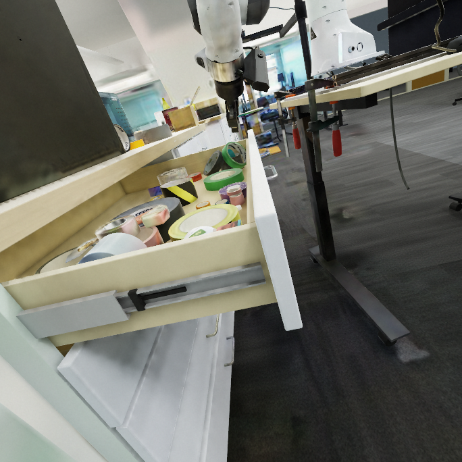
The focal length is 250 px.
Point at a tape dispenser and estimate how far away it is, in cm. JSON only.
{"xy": [119, 227], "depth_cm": 38.0}
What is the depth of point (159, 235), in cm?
40.0
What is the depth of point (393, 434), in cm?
68.8
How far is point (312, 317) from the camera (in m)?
1.11
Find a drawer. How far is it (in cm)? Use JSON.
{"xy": [209, 453], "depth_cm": 56.2}
